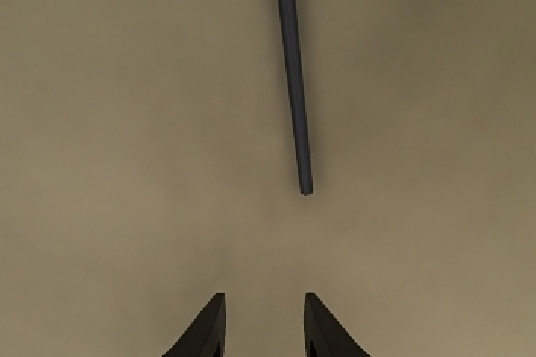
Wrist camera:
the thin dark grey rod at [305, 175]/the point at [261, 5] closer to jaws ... thin dark grey rod
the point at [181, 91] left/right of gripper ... left
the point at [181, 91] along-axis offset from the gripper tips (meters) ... 0.038
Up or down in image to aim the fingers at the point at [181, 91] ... up
